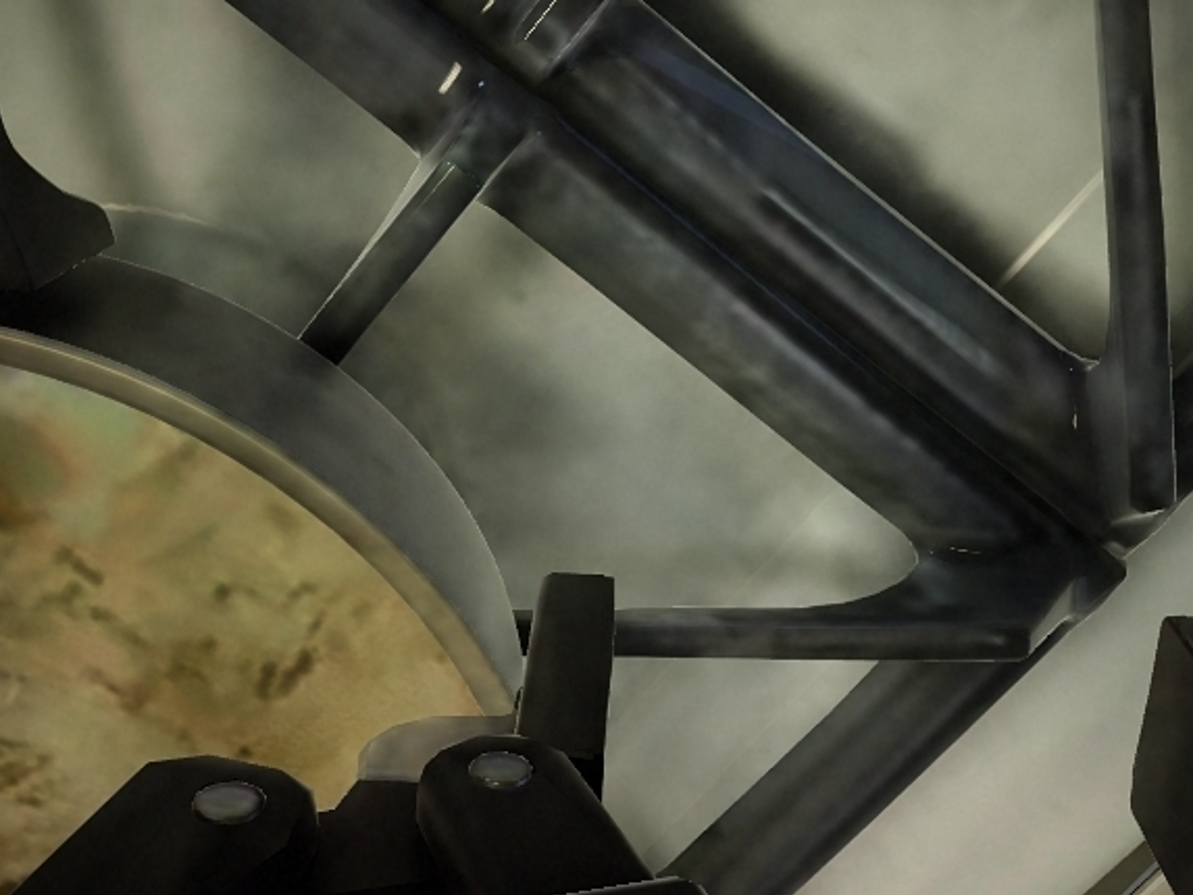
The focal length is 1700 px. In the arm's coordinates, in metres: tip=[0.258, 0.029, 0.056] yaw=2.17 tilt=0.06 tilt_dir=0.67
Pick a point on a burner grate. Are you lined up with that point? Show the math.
Burner grate: pixel (1146, 452)
Spot straight below the gripper: (786, 329)
Gap right in the image ≈ 0.053 m
Gap up in the image ≈ -0.009 m
Image right, in the arm's axes = (cos(yaw), sin(yaw)) = (cos(2.17), sin(2.17)) = (-0.564, 0.826)
Image up, in the arm's axes = (-sin(yaw), cos(yaw)) = (-0.826, -0.564)
Move = gap right × image right + gap up × image up = 0.053 × (-0.564, 0.826) + (-0.009) × (-0.826, -0.564) = (-0.022, 0.049) m
New position = tip + move = (0.258, 0.029) + (-0.022, 0.049) = (0.236, 0.078) m
Length of the move = √((-0.022)² + 0.049²) = 0.054 m
Lined up (within 0.02 m)? 0.054 ≥ 0.02, so no
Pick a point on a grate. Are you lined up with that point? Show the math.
Grate: pixel (965, 615)
Spot straight below the gripper: (786, 329)
Gap right in the image ≈ 0.032 m
Gap up in the image ≈ -0.041 m
Image right, in the arm's axes = (cos(yaw), sin(yaw)) = (cos(2.17), sin(2.17)) = (-0.564, 0.826)
Image up, in the arm's axes = (-sin(yaw), cos(yaw)) = (-0.826, -0.564)
Move = gap right × image right + gap up × image up = 0.032 × (-0.564, 0.826) + (-0.041) × (-0.826, -0.564) = (0.016, 0.050) m
New position = tip + move = (0.258, 0.029) + (0.016, 0.050) = (0.274, 0.079) m
Length of the move = √(0.016² + 0.050²) = 0.052 m
Lined up (within 0.02 m)? 0.052 ≥ 0.02, so no
